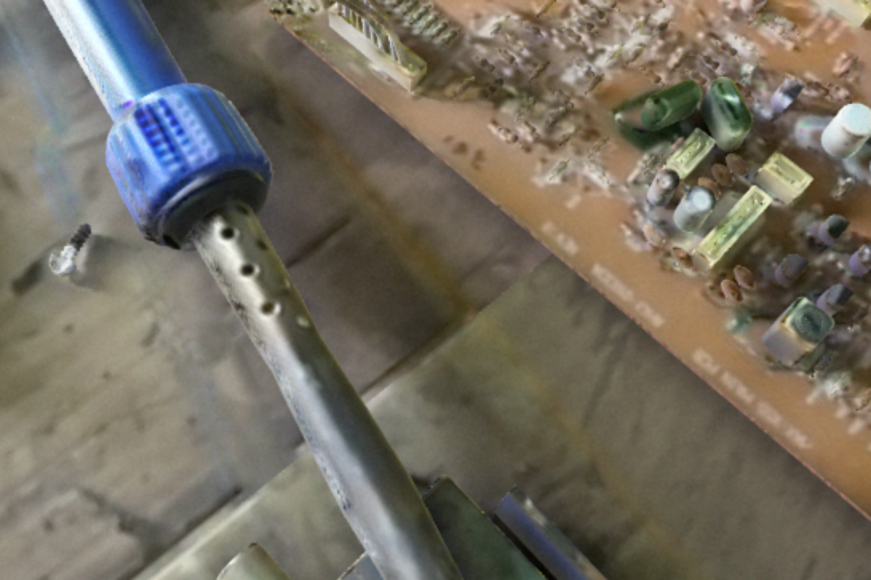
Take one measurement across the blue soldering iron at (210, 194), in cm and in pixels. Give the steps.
True size ≈ 2.5 cm
Edge pixels: (141, 233), (271, 162)
Apparent size = √((271 - 141)² + (233 - 162)²) = 148 px
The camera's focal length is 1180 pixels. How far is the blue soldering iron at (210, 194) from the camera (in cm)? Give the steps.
Depth = focal length · true size / apparent size = 1180 · 2.5 / 148 = 19.9 cm
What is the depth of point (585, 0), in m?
0.234
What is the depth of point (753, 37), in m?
0.231
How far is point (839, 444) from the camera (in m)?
0.200
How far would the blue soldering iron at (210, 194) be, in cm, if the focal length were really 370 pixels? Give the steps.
Depth = focal length · true size / apparent size = 370 · 2.5 / 148 = 6.2 cm
